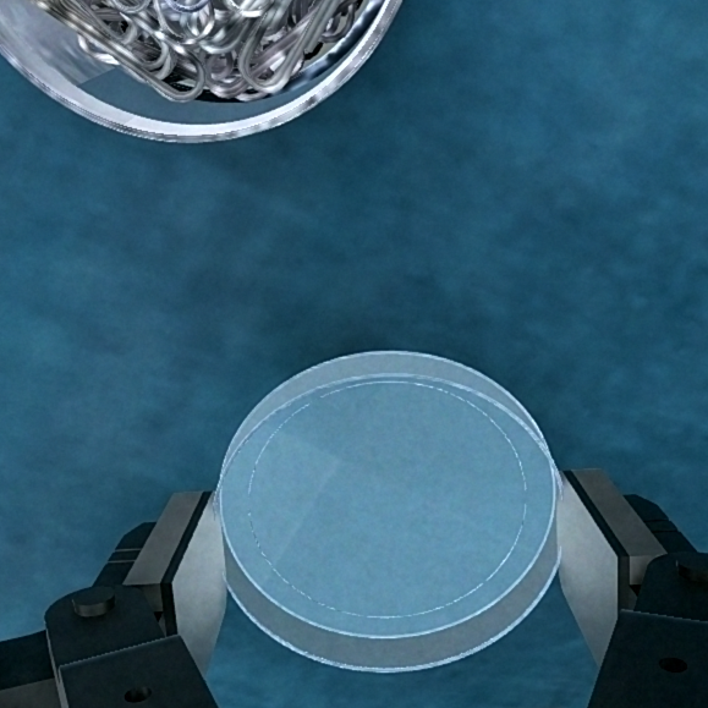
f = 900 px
In camera coordinates, the point at (586, 471) has a depth of 15 cm.
In camera coordinates, the paper clip at (209, 4) has a depth of 12 cm.
In camera coordinates, the clear round jar lid at (411, 456) has a depth of 16 cm.
